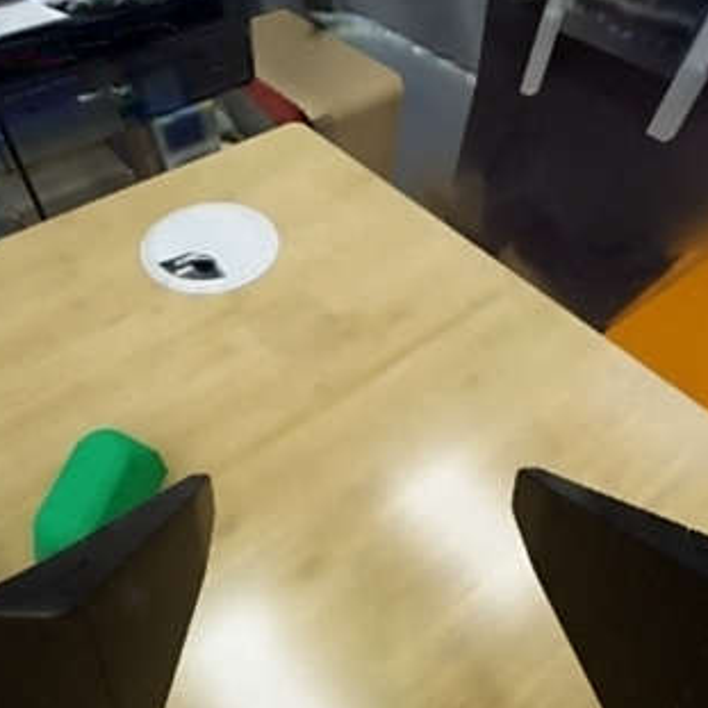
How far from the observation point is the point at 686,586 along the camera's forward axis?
2.44 inches

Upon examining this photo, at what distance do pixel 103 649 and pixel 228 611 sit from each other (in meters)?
0.166

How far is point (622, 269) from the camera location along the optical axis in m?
1.594

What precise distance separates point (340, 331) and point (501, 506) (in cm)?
14.0

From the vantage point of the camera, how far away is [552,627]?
204mm

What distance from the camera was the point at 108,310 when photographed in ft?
1.045

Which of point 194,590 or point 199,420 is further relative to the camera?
point 199,420

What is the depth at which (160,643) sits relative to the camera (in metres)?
0.069

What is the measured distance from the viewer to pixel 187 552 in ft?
0.270

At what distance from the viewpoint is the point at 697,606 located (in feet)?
0.197

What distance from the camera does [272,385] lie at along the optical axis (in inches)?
11.23

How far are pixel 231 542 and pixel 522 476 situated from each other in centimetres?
16.3

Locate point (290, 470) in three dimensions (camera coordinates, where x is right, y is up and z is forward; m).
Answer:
(-0.035, -0.066, 0.249)

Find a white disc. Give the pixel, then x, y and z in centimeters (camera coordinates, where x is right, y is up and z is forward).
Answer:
[199, 228], at (-11.2, 7.4, 37.3)

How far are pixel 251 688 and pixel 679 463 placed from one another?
0.779 feet

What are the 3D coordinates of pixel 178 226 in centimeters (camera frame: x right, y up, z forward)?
(-12.7, 7.6, 37.4)
